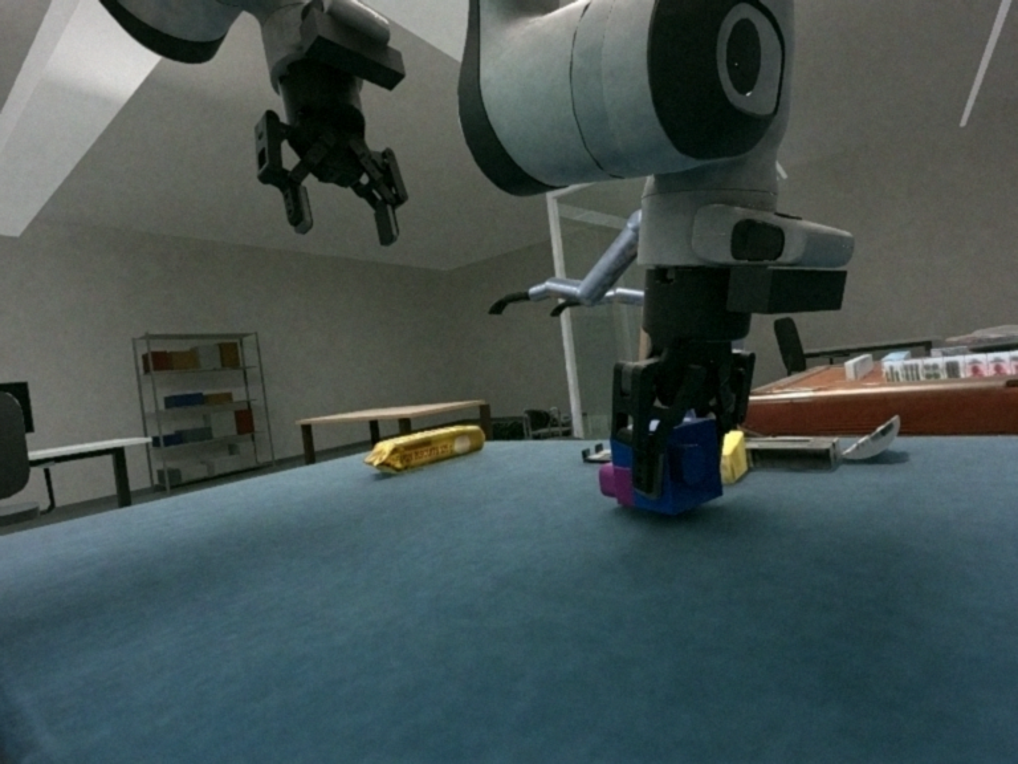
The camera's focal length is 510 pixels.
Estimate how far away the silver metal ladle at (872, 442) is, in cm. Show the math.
True size ≈ 5.8 cm
Opposite edges: (848, 458), (899, 426)
Size in the image = √((899 − 848)² + (458 − 426)²) = 60 px
Distance from the camera = focal length × true size / size in the image = 510 × 5.8 / 60 = 49.3 cm
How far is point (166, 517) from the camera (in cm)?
62.3
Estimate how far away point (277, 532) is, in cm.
49.1
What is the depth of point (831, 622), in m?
0.23
